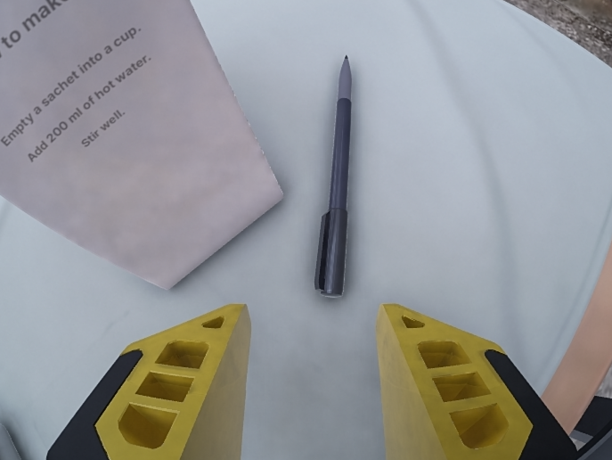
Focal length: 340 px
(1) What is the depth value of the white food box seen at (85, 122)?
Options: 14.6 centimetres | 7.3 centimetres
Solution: 7.3 centimetres
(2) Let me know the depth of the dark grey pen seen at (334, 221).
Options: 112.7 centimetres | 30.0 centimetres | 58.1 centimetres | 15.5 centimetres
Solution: 15.5 centimetres
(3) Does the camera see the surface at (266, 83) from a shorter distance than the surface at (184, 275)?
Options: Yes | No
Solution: No
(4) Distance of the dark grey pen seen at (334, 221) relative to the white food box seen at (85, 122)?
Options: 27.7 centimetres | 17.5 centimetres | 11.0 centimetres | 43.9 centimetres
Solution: 11.0 centimetres
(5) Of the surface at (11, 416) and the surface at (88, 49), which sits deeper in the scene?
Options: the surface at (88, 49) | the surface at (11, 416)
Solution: the surface at (11, 416)
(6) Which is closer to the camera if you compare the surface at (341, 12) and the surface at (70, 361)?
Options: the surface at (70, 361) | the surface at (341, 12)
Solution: the surface at (70, 361)
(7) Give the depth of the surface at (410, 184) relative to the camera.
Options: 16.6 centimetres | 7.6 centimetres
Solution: 16.6 centimetres
